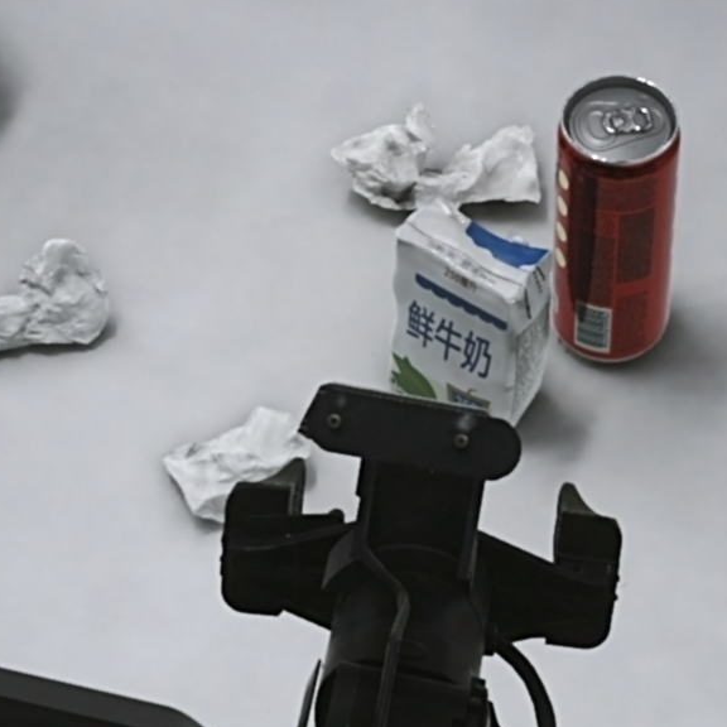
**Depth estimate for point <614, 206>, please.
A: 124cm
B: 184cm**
B

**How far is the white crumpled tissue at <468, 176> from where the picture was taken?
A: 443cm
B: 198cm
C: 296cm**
B

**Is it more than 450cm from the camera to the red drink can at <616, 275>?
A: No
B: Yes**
A

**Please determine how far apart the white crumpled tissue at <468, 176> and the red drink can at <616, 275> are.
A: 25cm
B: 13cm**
B

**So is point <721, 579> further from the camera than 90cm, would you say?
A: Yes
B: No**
A

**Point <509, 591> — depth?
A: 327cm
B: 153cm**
B

